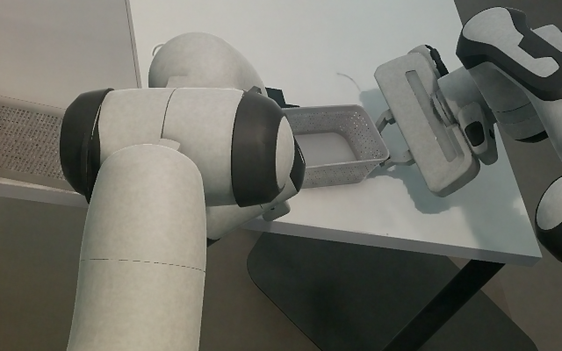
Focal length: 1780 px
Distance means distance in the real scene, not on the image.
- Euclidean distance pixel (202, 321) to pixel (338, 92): 79 centimetres
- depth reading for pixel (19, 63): 203 centimetres
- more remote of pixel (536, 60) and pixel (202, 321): Pixel (202, 321)
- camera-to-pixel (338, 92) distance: 248 centimetres
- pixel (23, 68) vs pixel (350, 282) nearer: Pixel (23, 68)
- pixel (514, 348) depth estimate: 349 centimetres
